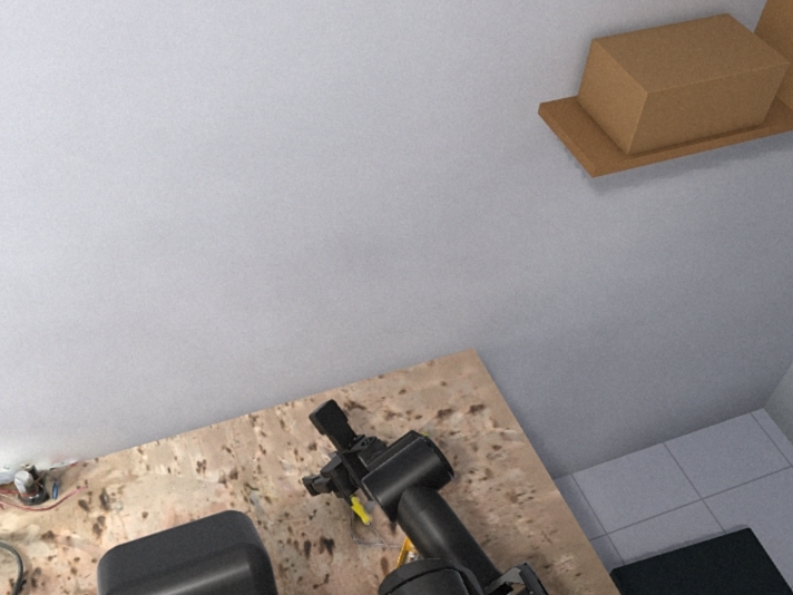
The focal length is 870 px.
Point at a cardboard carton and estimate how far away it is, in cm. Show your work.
Pixel: (630, 101)
Opposite edges: (671, 23), (693, 139)
Size in the image = sqrt((693 - 671)**2 + (139 - 23)**2) = 118 px
Actual size ~ 18.5 cm
Depth = focal length * actual size / size in the image = 870 * 18.5 / 118 = 136.4 cm
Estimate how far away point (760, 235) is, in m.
1.922
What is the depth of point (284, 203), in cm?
135.2
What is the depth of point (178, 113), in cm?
116.8
